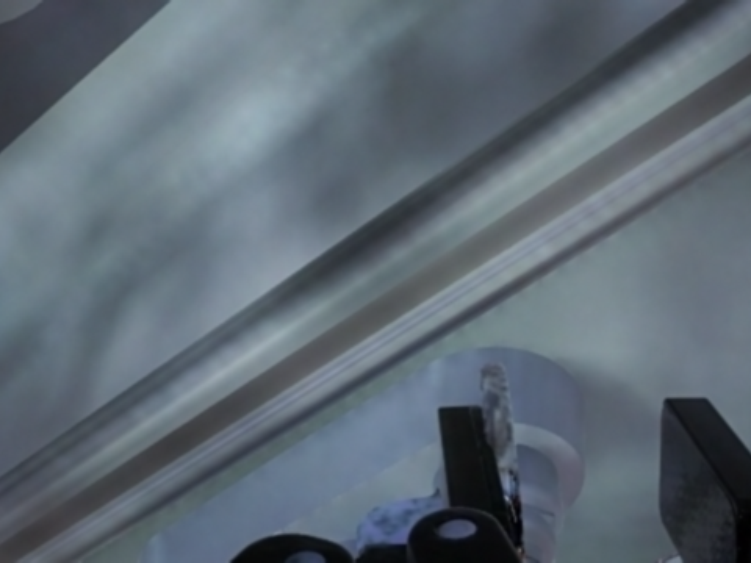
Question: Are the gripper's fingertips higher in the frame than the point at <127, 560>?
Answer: yep

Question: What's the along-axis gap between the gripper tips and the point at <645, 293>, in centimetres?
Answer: 9.4 cm

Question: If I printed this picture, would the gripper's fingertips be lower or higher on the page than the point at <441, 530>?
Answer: higher

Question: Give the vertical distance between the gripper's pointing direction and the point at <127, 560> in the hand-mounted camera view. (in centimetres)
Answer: down by 9.9 cm

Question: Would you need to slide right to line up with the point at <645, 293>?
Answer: yep

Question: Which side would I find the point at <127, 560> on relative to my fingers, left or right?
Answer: left

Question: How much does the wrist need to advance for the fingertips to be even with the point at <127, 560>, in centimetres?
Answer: 13.6 cm

